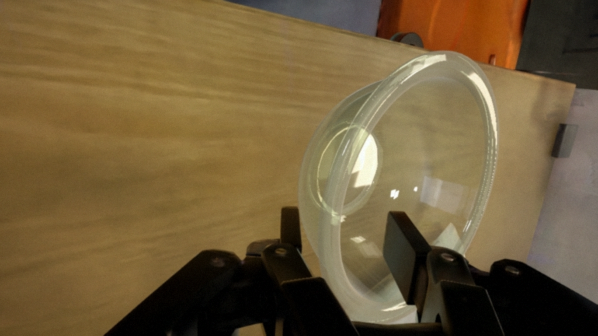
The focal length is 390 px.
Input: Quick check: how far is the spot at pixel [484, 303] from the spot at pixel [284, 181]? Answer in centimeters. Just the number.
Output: 18.6
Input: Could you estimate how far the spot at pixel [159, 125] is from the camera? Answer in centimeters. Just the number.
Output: 20.7
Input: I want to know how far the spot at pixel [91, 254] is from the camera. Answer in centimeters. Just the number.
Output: 20.3
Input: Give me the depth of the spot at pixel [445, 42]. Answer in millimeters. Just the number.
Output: 609
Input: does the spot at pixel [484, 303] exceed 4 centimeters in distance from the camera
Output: Yes.
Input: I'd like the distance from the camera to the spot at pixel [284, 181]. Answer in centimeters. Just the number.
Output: 27.1
